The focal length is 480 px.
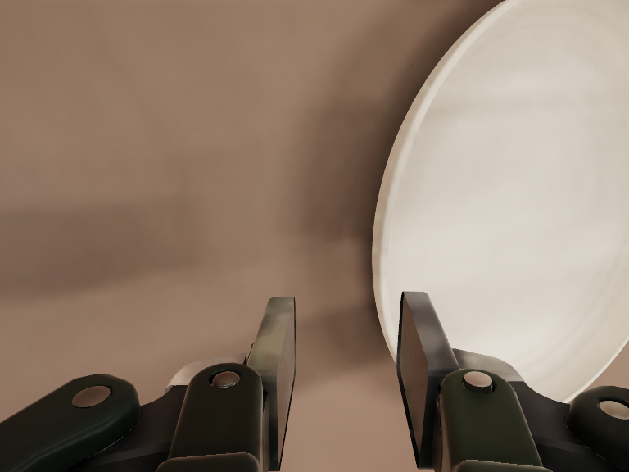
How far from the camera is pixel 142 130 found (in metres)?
0.15

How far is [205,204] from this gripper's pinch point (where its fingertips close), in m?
0.07

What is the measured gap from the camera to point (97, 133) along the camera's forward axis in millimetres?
142

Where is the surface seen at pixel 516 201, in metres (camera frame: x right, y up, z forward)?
(0.096, 0.016, 0.222)

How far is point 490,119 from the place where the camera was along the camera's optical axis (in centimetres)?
20.2

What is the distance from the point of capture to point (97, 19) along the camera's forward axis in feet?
0.44

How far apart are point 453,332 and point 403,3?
14.4 cm

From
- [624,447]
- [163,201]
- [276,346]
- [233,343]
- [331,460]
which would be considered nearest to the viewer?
[624,447]

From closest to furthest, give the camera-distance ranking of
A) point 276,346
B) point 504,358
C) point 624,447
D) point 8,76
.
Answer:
point 624,447, point 276,346, point 8,76, point 504,358

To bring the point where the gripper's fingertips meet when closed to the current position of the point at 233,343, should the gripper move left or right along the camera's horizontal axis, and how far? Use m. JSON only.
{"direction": "left", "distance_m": 0.037}

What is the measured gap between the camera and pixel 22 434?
66 mm

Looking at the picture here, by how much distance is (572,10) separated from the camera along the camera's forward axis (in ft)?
0.64

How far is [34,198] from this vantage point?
13.9cm

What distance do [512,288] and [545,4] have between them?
0.13 meters

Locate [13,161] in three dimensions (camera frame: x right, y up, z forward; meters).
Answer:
(-0.082, 0.021, 0.135)

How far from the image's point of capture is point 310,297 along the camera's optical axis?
7.46 inches

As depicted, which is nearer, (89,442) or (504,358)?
(89,442)

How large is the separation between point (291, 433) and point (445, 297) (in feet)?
0.29

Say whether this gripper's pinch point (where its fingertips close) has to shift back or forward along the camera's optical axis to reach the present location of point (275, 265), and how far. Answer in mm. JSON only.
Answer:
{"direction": "forward", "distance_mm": 56}

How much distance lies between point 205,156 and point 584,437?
0.424ft

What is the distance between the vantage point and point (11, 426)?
67 millimetres

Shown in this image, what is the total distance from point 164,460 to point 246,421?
1.5 centimetres

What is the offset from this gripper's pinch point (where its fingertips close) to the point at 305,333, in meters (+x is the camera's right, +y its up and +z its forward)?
(-0.010, -0.016, 0.070)

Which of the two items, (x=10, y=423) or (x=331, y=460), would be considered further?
(x=331, y=460)

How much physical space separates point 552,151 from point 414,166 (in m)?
0.09

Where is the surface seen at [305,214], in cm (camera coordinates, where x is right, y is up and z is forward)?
(-0.3, 0.8, 17.9)

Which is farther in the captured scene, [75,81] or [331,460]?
[331,460]
